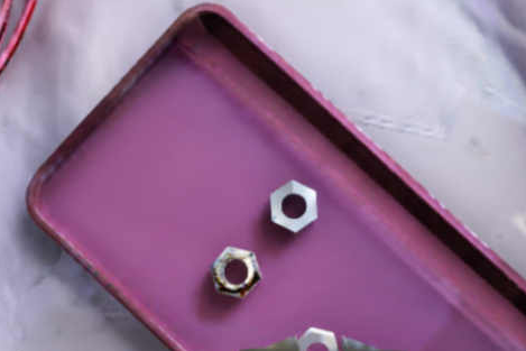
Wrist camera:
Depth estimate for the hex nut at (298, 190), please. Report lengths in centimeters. It's 26.5 cm away.
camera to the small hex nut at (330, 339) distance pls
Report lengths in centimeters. It's roughly 22.4 cm from the lens.
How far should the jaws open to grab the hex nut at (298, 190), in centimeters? Somewhere near 1.4 cm.
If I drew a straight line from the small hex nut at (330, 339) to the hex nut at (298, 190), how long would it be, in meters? My estimate is 0.053 m.
